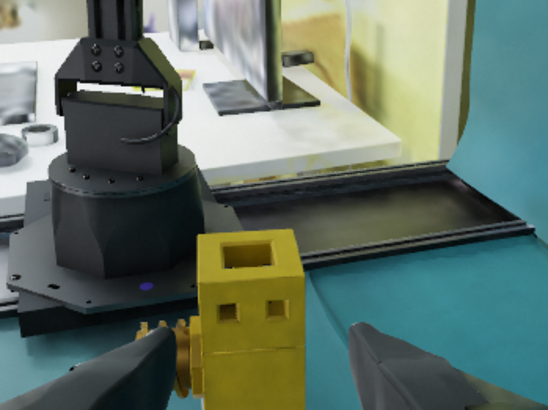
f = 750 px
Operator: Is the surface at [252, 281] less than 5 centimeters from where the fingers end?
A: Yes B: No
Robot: A
